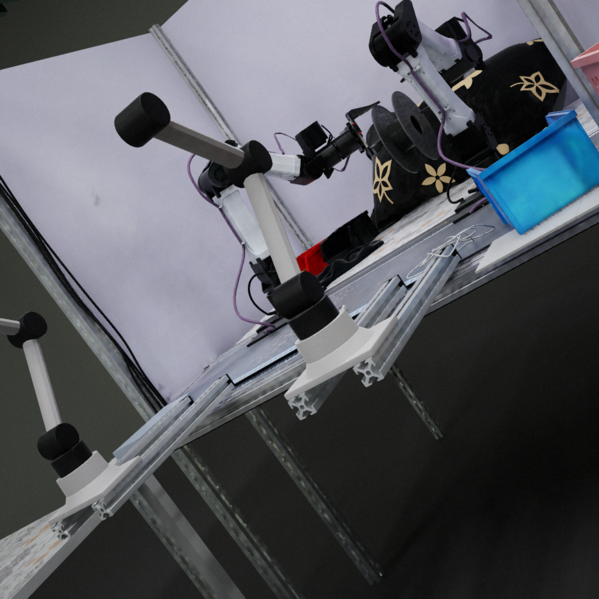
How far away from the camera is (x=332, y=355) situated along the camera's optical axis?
1101mm

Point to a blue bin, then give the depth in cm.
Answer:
(519, 199), 128.3 cm

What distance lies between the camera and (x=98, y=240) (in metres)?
2.230

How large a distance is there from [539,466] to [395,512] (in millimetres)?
536

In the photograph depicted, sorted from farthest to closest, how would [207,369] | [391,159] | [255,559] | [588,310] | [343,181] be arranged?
[588,310] > [343,181] > [391,159] > [207,369] > [255,559]

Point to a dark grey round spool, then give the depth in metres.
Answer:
[405,149], 2.201 metres

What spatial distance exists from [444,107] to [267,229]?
789mm

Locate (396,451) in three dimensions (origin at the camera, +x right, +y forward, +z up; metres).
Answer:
(0.361, 3.216, -0.563)

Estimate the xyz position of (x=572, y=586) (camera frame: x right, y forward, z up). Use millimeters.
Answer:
(574, 1822, -603)

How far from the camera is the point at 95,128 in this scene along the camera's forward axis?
2425mm

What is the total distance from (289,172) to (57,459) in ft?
3.412

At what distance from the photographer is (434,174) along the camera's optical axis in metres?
2.420

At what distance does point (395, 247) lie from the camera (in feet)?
6.842

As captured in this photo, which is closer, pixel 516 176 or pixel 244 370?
pixel 516 176

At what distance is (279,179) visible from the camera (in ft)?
9.623

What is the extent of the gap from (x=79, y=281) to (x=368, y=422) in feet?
6.341

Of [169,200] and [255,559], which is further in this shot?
[169,200]

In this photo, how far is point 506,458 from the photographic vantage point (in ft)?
8.443

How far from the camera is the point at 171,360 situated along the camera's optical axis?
2228 mm
